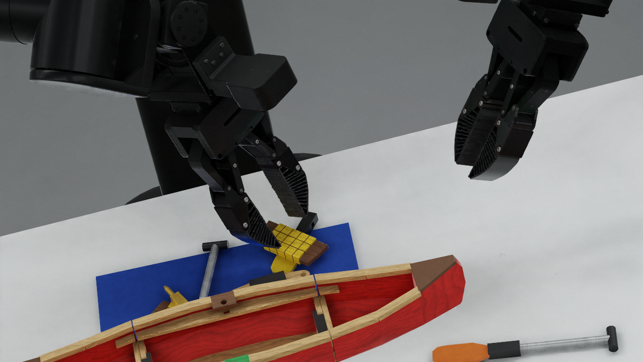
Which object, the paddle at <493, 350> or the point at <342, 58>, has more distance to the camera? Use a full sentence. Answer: Of the paddle at <493, 350> and the point at <342, 58>, the more distant from the viewpoint is the point at <342, 58>.
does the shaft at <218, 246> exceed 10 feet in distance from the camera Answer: No.
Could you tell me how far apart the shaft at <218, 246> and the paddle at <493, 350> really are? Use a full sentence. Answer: Between the shaft at <218, 246> and the paddle at <493, 350>, the distance is 1 foot.
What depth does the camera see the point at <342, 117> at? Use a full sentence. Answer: The distance between the lens and the point at <342, 117> is 12 feet.
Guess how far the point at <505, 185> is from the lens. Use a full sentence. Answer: The point at <505, 185> lies at roughly 7 feet from the camera.
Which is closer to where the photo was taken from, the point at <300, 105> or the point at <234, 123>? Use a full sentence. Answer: Of the two, the point at <300, 105> and the point at <234, 123>, the one nearest the camera is the point at <234, 123>.
